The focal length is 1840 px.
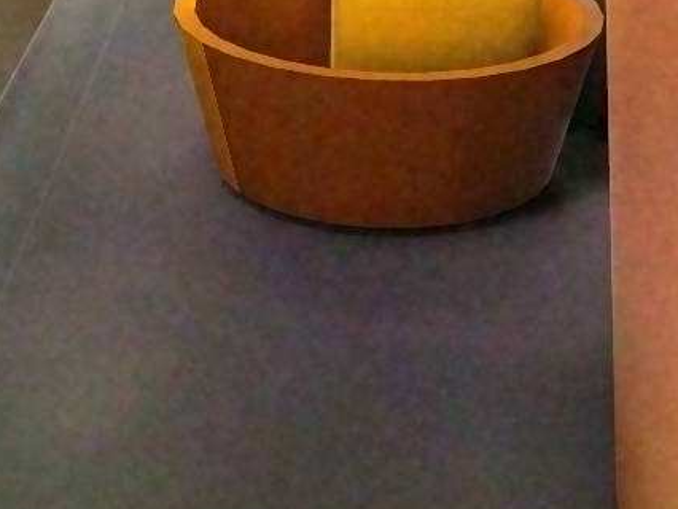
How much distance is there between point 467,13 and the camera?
0.568ft

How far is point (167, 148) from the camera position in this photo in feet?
0.623

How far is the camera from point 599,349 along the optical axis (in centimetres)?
15.2

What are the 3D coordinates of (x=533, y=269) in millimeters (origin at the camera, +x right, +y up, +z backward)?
(17, -1, -166)

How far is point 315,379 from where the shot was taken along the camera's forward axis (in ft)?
0.482

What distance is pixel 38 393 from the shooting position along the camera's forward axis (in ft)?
0.473

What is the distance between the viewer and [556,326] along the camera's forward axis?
0.511 ft

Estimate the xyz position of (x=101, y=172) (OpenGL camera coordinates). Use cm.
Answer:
(-2.4, 0.8, -18.4)

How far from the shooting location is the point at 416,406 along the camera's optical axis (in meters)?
0.143

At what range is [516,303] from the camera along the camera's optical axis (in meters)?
0.160

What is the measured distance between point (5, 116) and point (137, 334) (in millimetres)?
57

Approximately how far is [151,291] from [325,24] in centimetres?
4.8

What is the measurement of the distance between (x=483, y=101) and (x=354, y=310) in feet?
0.074
